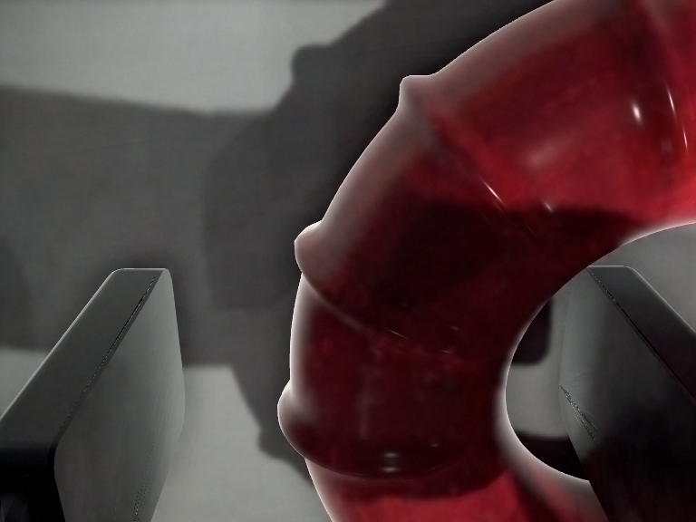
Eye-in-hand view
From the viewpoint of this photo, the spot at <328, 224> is 3.0 in away.
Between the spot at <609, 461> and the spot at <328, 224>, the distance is 1.5 in.
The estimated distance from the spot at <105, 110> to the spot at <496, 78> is 2.0 in.
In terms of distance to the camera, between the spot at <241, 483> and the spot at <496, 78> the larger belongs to the spot at <241, 483>.
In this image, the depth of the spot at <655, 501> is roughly 2.5 in.
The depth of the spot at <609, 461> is 2.9 in.
